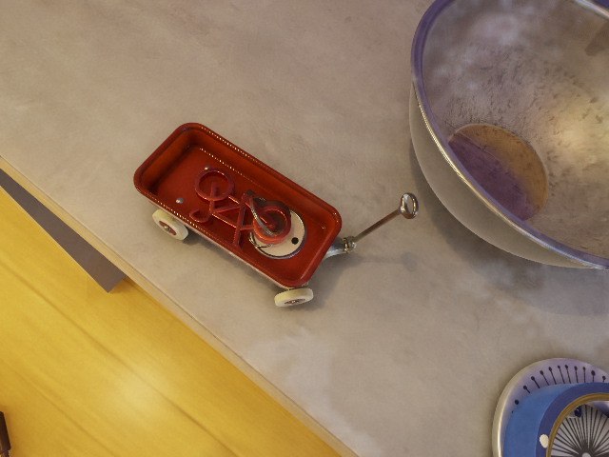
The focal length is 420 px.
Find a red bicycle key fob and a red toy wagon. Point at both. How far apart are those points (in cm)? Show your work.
Red bicycle key fob: at (262, 224), depth ≈ 20.8 cm
Red toy wagon: at (195, 149), depth ≈ 23.2 cm
Gap in the image plane ≈ 5.7 cm
Depth gap = 23.2 - 20.8 = 2.4 cm
Straight-line distance = sqrt(gap in the image plane^2 + depth gap^2) = sqrt(5.7^2 + 2.4^2) = 6.2 cm
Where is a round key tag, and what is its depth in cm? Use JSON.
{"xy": [284, 250], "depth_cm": 21.7}
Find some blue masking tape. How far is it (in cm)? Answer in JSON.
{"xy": [538, 440], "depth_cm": 19.8}
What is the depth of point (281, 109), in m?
0.286
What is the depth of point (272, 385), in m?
0.221
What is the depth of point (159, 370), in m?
0.908
